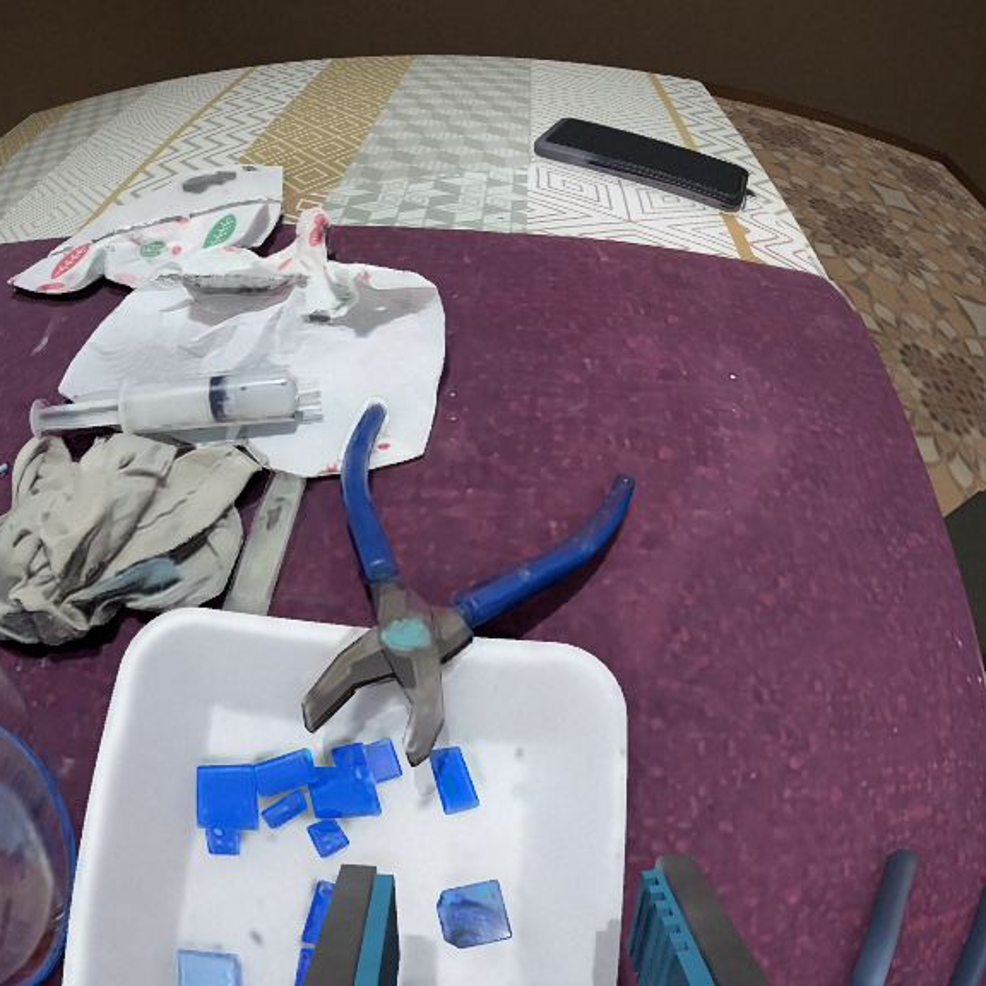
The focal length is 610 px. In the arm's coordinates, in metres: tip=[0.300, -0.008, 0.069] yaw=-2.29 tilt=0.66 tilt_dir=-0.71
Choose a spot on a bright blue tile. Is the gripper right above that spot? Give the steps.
Bright blue tile: pixel (290, 778)
Spot straight below the gripper: (494, 891)
Offset right in the image ≈ -0.060 m
Offset up in the image ≈ 0.032 m
Image right, in the arm's axes = (cos(yaw), sin(yaw)) = (cos(-2.29), sin(-2.29)) = (-0.659, -0.752)
Image up, in the arm's axes = (-sin(yaw), cos(yaw)) = (0.752, -0.659)
Move = offset right · image right + offset up · image up = -0.060 · (-0.659, -0.752) + 0.032 · (0.752, -0.659) = (0.064, 0.024) m
New position = tip + move = (0.300, -0.008) + (0.064, 0.024) = (0.364, 0.016) m
Distance to move = √(0.064² + 0.024²) = 0.068 m
Lined up (within 0.02 m)? 0.068 ≥ 0.02, so no
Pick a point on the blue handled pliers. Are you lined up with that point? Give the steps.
Blue handled pliers: pixel (392, 646)
Spot straight below the gripper: (494, 891)
Offset right in the image ≈ -0.029 m
Offset up in the image ≈ 0.069 m
Image right, in the arm's axes = (cos(yaw), sin(yaw)) = (cos(-2.29), sin(-2.29)) = (-0.659, -0.752)
Image up, in the arm's axes = (-sin(yaw), cos(yaw)) = (0.752, -0.659)
Move = offset right · image right + offset up · image up = -0.029 · (-0.659, -0.752) + 0.069 · (0.752, -0.659) = (0.071, -0.024) m
New position = tip + move = (0.300, -0.008) + (0.071, -0.024) = (0.371, -0.032) m
Distance to move = √(0.071² + (-0.024)²) = 0.075 m
Lined up (within 0.02 m)? 0.075 ≥ 0.02, so no
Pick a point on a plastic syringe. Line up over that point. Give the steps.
Plastic syringe: pixel (139, 397)
Spot straight below the gripper: (494, 891)
Offset right in the image ≈ -0.143 m
Offset up in the image ≈ 0.172 m
Image right, in the arm's axes = (cos(yaw), sin(yaw)) = (cos(-2.29), sin(-2.29)) = (-0.659, -0.752)
Image up, in the arm's axes = (-sin(yaw), cos(yaw)) = (0.752, -0.659)
Move = offset right · image right + offset up · image up = -0.143 · (-0.659, -0.752) + 0.172 · (0.752, -0.659) = (0.224, -0.006) m
New position = tip + move = (0.300, -0.008) + (0.224, -0.006) = (0.524, -0.014) m
Distance to move = √(0.224² + (-0.006)²) = 0.224 m
Lined up already (within 0.02 m)? 0.224 ≥ 0.02, so no
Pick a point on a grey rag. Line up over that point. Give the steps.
Grey rag: pixel (130, 488)
Spot straight below the gripper: (494, 891)
Offset right in the image ≈ -0.133 m
Offset up in the image ≈ 0.128 m
Image right, in the arm's axes = (cos(yaw), sin(yaw)) = (cos(-2.29), sin(-2.29)) = (-0.659, -0.752)
Image up, in the arm's axes = (-sin(yaw), cos(yaw)) = (0.752, -0.659)
Move = offset right · image right + offset up · image up = -0.133 · (-0.659, -0.752) + 0.128 · (0.752, -0.659) = (0.184, 0.016) m
New position = tip + move = (0.300, -0.008) + (0.184, 0.016) = (0.484, 0.008) m
Distance to move = √(0.184² + 0.016²) = 0.185 m
Lined up already (within 0.02 m)? 0.185 ≥ 0.02, so no
